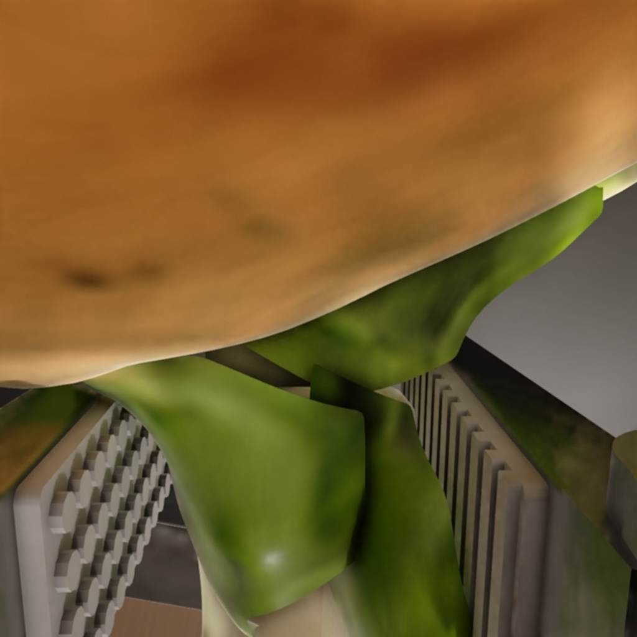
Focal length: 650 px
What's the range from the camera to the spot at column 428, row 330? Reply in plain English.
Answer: From the lens, the spot at column 428, row 330 is about 7.3 centimetres away.
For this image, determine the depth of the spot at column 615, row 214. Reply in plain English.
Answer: Seen from the camera, the spot at column 615, row 214 lies at a depth of 17.4 centimetres.
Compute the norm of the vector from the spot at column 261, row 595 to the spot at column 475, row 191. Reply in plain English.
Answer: distance from the spot at column 261, row 595 to the spot at column 475, row 191 is roughly 4.4 centimetres
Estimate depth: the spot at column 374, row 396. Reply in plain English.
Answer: The distance from the camera to the spot at column 374, row 396 is 6.9 centimetres.
